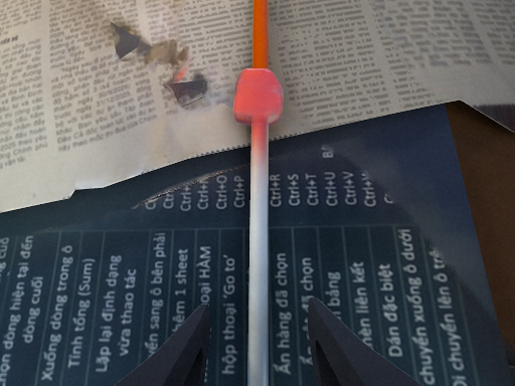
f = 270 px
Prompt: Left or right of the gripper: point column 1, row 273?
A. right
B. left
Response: B.

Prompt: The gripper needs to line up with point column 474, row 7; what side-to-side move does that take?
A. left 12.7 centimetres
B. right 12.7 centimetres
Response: B.

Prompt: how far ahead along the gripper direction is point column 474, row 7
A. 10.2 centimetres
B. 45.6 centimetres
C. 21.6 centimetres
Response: A.

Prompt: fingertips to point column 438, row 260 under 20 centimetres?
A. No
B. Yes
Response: B.

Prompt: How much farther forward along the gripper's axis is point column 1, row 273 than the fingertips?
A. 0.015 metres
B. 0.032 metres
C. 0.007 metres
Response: B.

